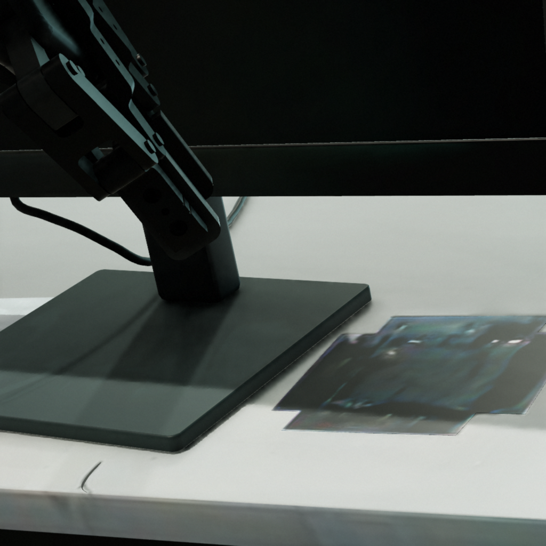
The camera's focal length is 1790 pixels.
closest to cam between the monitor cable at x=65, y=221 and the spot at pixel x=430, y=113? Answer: the spot at pixel x=430, y=113
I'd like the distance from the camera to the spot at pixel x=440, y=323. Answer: approximately 107.7 centimeters
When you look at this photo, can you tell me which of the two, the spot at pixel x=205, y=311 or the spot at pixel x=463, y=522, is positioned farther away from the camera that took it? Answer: the spot at pixel x=205, y=311
